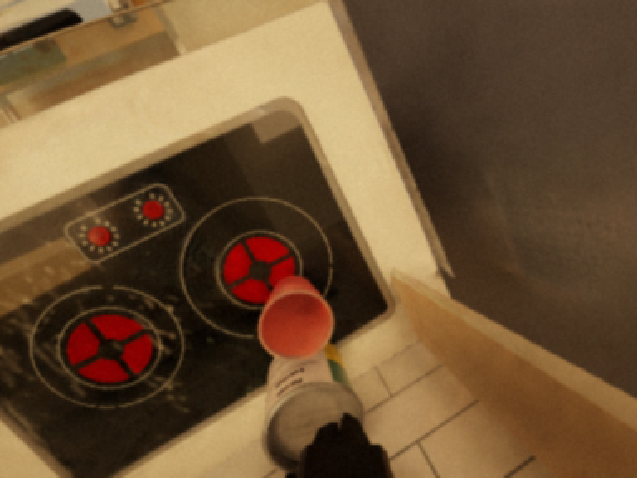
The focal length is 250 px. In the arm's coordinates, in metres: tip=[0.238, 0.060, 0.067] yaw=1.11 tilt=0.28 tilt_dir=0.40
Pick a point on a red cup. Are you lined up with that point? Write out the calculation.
Red cup: pixel (281, 327)
Going straight down, the gripper lands at: (331, 398)
Gap right in the picture ≈ -0.030 m
Gap up in the picture ≈ 0.041 m
Picture right, in the arm's axes = (cos(yaw), sin(yaw)) = (cos(1.11), sin(1.11)) = (0.445, 0.896)
Picture up, in the arm's axes = (-sin(yaw), cos(yaw)) = (-0.896, 0.445)
Move = gap right · picture right + gap up · picture up = -0.030 · (0.445, 0.896) + 0.041 · (-0.896, 0.445) = (-0.050, -0.009) m
Goal = tip + move = (0.238, 0.060) + (-0.050, -0.009) = (0.188, 0.051) m
Distance to move = √((-0.050)² + (-0.009)²) = 0.051 m
Lined up (within 0.02 m)? 0.051 ≥ 0.02, so no
